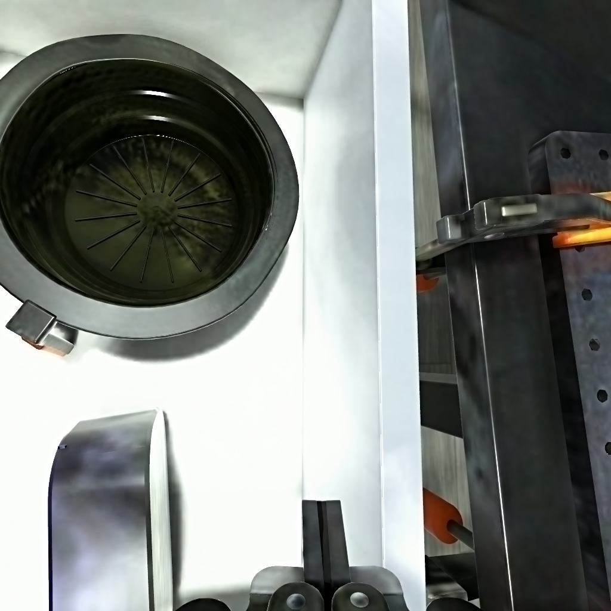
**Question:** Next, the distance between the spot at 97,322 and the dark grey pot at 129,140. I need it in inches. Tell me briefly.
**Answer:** Around 5.9 inches, point to point.

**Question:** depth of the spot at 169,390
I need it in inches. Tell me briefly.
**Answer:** 11.4 inches.

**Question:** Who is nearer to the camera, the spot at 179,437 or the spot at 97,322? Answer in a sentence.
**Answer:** The spot at 97,322 is closer to the camera.

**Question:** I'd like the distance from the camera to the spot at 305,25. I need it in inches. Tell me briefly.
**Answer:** Maybe 10.5 inches.

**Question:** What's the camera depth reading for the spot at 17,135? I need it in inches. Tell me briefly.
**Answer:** 9.3 inches from the camera.

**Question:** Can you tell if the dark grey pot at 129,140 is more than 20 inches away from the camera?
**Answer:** nope

